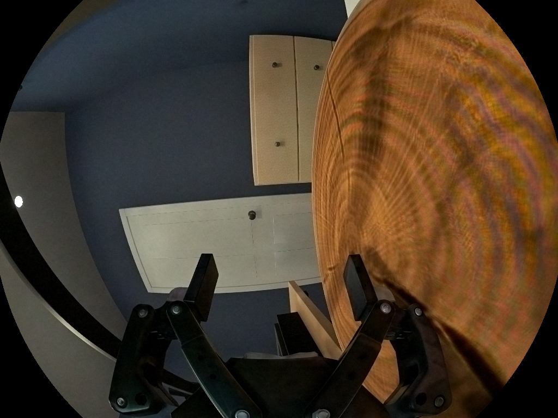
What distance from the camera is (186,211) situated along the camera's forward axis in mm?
1415

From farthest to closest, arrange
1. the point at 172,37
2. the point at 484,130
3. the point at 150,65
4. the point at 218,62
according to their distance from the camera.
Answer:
the point at 218,62 > the point at 150,65 > the point at 172,37 > the point at 484,130

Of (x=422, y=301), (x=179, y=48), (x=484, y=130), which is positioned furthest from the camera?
(x=179, y=48)

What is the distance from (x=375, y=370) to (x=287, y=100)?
97.5 centimetres

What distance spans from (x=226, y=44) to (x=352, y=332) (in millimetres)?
1333

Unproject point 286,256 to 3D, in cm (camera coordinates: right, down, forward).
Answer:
(6.3, 40.4, 166.0)

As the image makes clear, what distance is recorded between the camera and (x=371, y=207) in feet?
0.401

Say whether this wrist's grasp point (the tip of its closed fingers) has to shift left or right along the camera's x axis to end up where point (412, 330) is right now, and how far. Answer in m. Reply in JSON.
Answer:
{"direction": "right", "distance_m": 0.063}

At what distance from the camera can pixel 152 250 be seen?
1464 millimetres

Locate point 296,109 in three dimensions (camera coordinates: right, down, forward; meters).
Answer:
(0.082, -0.474, 0.859)

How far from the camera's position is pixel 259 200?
1.463 m

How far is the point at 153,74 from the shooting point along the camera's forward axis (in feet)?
3.331

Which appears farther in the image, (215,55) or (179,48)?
(215,55)

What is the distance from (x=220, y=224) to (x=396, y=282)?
4.875 feet

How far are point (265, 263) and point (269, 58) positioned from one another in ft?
4.909

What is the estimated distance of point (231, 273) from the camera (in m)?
1.641

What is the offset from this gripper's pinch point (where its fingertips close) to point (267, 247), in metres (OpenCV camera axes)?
(-0.098, 0.288, 1.478)

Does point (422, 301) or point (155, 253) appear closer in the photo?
point (422, 301)

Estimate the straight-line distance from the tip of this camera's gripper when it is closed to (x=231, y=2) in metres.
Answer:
0.950

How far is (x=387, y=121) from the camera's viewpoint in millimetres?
93

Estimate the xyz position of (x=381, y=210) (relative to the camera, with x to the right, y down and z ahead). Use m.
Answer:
(0.063, 0.001, 0.111)

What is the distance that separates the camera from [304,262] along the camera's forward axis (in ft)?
5.613

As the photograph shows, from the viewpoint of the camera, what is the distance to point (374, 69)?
9.2 cm

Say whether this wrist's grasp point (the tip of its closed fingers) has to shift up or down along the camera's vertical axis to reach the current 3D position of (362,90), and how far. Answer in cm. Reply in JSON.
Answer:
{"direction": "up", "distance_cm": 11.2}

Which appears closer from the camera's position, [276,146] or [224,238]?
[276,146]

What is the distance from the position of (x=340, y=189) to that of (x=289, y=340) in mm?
600

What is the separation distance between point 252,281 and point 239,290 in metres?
0.165
